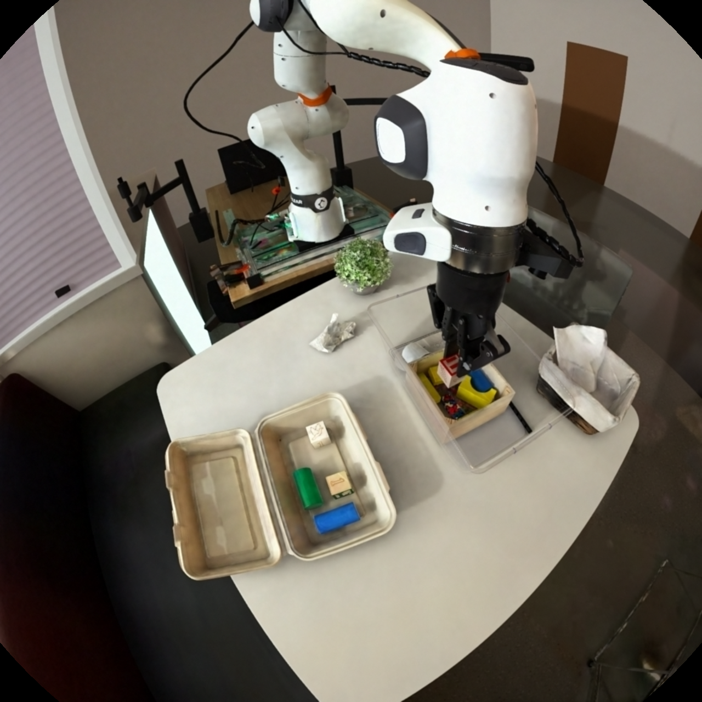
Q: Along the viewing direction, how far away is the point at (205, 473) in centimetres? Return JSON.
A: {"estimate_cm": 44}
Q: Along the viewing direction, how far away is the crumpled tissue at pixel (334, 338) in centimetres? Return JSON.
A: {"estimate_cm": 64}
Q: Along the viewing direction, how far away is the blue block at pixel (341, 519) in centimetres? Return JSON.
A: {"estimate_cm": 39}
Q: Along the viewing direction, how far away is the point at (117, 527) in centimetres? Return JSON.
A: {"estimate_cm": 62}
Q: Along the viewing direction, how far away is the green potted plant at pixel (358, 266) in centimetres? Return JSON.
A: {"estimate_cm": 65}
